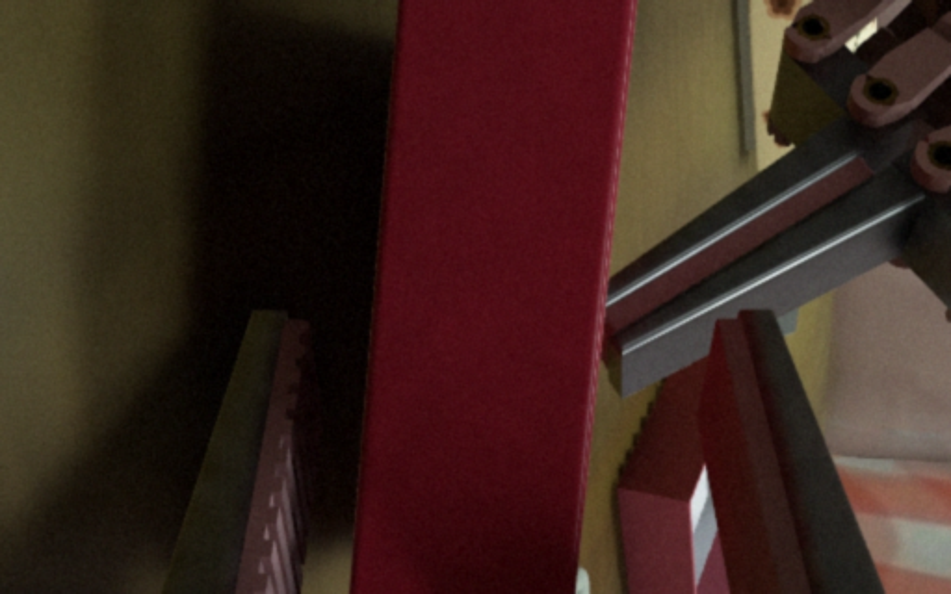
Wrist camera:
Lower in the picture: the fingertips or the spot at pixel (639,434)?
the spot at pixel (639,434)
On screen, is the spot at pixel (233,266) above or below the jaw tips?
above
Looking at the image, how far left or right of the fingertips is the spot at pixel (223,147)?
left by 0.04 metres
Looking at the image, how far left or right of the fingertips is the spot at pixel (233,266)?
left by 0.04 metres
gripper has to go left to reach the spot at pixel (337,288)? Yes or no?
yes
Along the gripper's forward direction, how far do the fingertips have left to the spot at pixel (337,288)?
0.02 metres
